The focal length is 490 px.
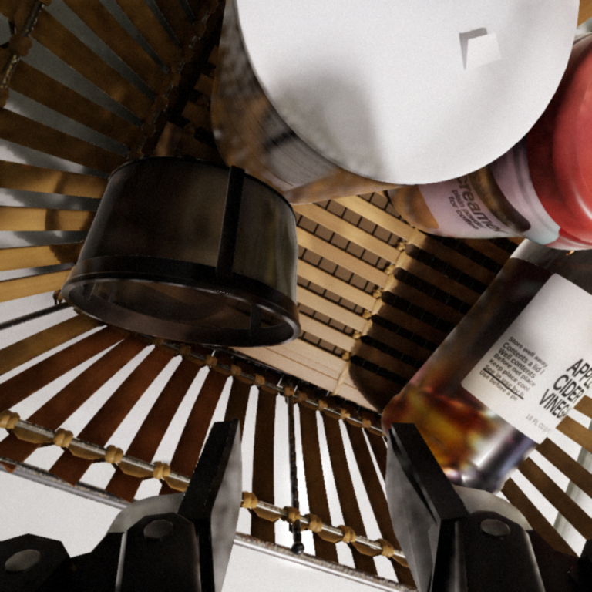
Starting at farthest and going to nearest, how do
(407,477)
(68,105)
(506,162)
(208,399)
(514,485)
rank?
(514,485), (208,399), (68,105), (506,162), (407,477)

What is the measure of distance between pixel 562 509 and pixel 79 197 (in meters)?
0.285

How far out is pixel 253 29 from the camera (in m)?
0.104

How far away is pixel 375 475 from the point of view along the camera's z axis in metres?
0.243

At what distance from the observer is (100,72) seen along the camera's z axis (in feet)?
0.604

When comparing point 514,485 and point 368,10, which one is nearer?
point 368,10

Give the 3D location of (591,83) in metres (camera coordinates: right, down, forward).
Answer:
(0.081, -0.058, 0.135)

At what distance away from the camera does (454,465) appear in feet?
0.725

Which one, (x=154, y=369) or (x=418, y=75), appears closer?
(x=418, y=75)

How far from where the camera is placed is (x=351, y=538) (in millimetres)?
197

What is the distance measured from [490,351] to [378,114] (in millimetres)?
146

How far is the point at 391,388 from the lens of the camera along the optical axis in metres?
0.278

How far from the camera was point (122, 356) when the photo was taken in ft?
0.717

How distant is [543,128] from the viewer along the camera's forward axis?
0.140 meters

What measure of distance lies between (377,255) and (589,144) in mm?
136

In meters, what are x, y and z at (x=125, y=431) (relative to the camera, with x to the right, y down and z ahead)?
(-0.089, 0.071, 0.257)

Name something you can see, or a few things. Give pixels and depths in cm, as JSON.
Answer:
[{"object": "dark round container", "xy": [205, 266], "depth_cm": 15.5}]

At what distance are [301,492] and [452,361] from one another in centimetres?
12.1
